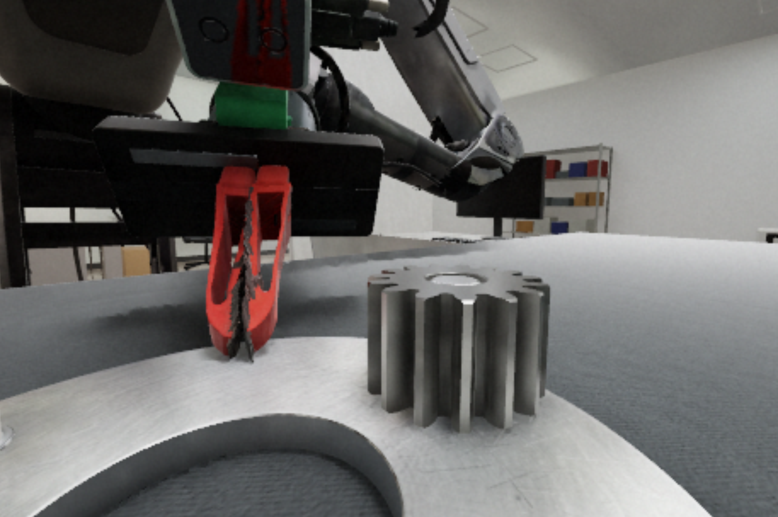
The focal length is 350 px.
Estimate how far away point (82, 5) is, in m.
0.34
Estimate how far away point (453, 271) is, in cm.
9.3
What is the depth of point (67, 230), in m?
0.43
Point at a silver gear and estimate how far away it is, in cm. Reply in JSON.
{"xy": [457, 380], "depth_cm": 6.6}
